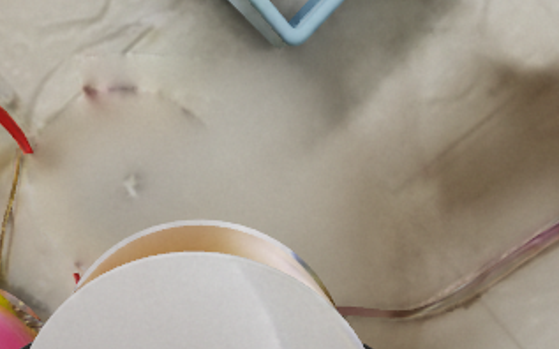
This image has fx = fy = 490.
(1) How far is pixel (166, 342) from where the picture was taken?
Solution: 3.3 inches.
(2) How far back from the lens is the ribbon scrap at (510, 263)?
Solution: 8.1 inches.
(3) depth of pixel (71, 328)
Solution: 3.2 inches.
